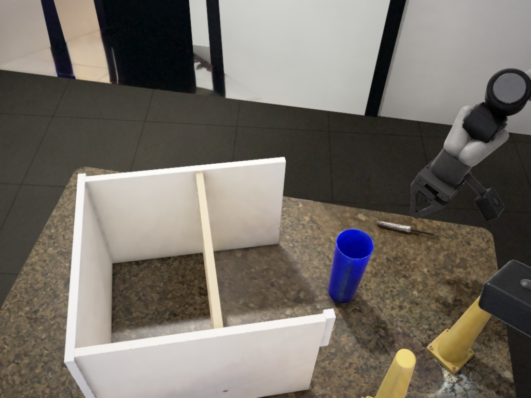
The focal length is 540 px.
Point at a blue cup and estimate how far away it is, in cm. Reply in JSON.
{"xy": [344, 267], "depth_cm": 92.5}
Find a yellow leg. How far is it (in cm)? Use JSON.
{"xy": [461, 336], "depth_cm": 90.6}
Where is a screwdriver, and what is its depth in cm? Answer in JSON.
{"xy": [391, 225], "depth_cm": 113.3}
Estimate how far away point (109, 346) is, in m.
0.692
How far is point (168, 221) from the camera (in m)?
0.989
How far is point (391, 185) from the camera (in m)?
2.446
